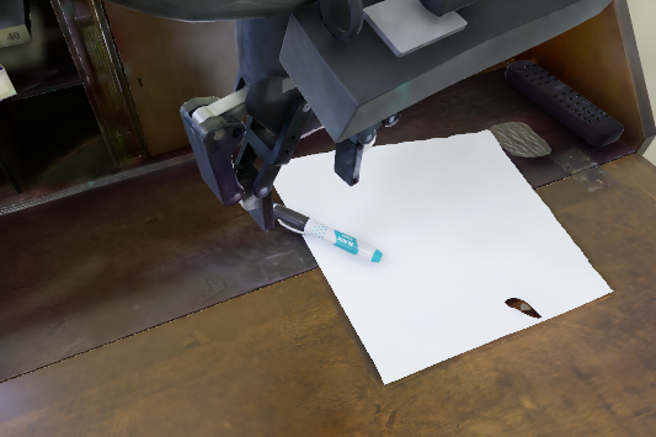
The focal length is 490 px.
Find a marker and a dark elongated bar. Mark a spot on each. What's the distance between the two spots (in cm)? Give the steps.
Marker: at (346, 240), depth: about 51.7 cm
Dark elongated bar: at (523, 70), depth: about 70.2 cm
Offset in the image plane: about 36.5 cm
Depth offset = 70.2 - 51.7 = 18.5 cm
Distance = sqrt(offset in the image plane^2 + depth offset^2) = sqrt(36.5^2 + 18.5^2) = 40.9 cm
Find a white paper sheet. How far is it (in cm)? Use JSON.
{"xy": [472, 255], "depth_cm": 52.0}
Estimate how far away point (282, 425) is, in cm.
42.1
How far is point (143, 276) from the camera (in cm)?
52.3
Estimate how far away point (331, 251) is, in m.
0.529
